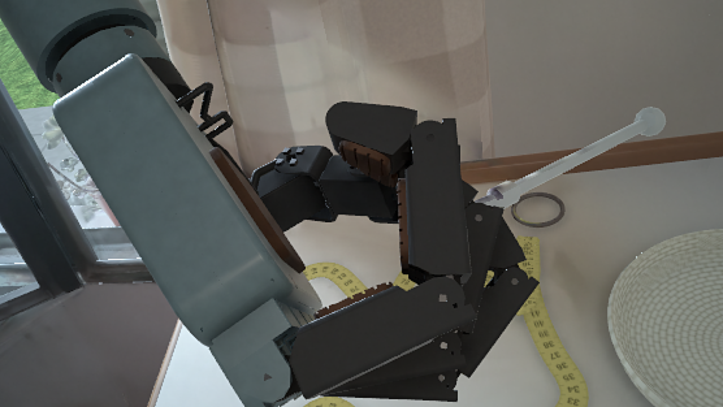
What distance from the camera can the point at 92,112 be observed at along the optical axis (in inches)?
7.46

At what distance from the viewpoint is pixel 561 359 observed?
46.1 cm

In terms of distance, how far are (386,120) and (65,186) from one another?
37.40 inches

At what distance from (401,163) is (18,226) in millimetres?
871

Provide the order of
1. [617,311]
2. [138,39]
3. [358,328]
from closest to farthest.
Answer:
1. [358,328]
2. [138,39]
3. [617,311]

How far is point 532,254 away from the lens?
0.541 m

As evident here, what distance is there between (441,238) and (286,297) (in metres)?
0.047

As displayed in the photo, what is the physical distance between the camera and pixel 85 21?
0.233 m

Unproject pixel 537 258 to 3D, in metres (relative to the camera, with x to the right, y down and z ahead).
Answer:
(0.143, 0.044, 0.536)

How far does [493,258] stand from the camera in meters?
0.258

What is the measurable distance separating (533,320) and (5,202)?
0.742m

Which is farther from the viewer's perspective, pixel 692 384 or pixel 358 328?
pixel 692 384

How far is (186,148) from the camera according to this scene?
0.610 feet

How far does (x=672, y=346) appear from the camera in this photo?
450 millimetres

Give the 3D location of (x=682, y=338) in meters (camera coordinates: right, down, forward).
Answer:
(0.219, 0.093, 0.454)

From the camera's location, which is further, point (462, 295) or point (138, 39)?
point (138, 39)

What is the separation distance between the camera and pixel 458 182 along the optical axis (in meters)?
0.188
